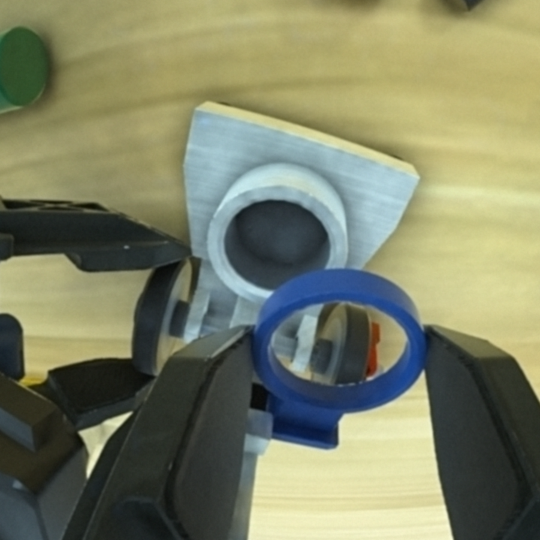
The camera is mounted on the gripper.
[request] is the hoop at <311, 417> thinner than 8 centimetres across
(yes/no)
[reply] yes
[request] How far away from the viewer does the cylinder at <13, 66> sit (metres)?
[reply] 0.080 metres
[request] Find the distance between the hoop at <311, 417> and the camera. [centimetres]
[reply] 9.5 centimetres
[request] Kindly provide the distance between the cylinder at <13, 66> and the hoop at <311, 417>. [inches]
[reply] 5.8 inches
